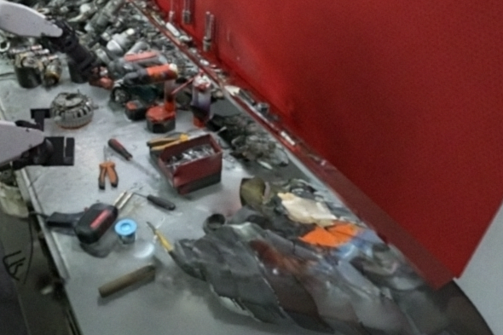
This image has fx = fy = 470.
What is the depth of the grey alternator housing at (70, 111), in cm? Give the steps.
Actual size ≈ 13.4 cm
Edges: (57, 126), (86, 95)
Apparent size = √((86 − 57)² + (126 − 95)²) = 42 px
Distance from the camera = focal length × actual size / apparent size = 470 × 13.4 / 42 = 150.0 cm
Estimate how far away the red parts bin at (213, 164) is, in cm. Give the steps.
Actual size ≈ 17.3 cm
Edges: (161, 169), (221, 149)
Apparent size = √((221 − 161)² + (169 − 149)²) = 63 px
Distance from the camera = focal length × actual size / apparent size = 470 × 17.3 / 63 = 129.1 cm
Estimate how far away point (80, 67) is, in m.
1.535
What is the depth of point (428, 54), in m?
0.916
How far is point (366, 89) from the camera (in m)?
1.087
